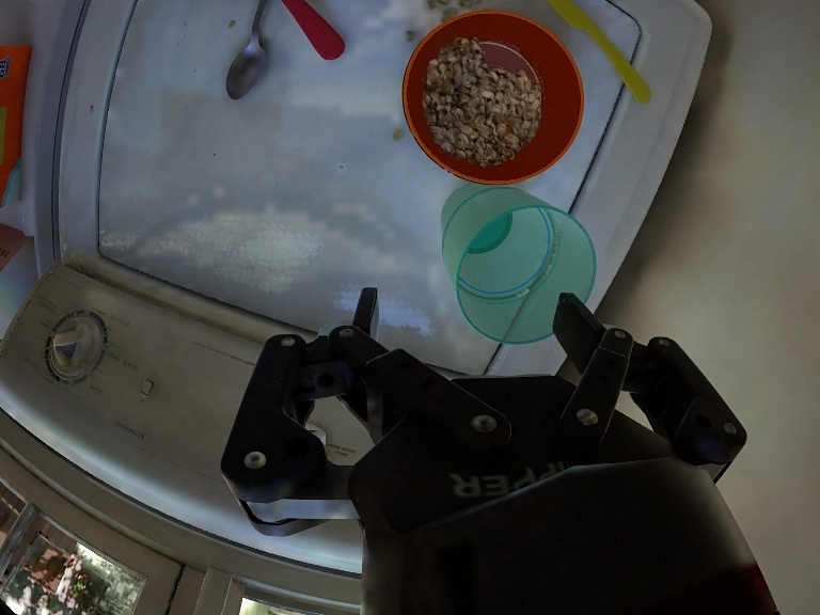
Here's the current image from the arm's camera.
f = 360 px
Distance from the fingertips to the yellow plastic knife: 11.2 inches.
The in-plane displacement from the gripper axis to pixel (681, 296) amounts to 10.2 inches right and 2.1 inches down.
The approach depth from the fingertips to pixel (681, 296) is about 4.5 inches.
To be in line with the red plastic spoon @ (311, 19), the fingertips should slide 4.2 inches left.
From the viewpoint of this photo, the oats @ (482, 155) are 9.3 inches away.
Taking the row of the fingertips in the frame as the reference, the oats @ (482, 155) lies above it.
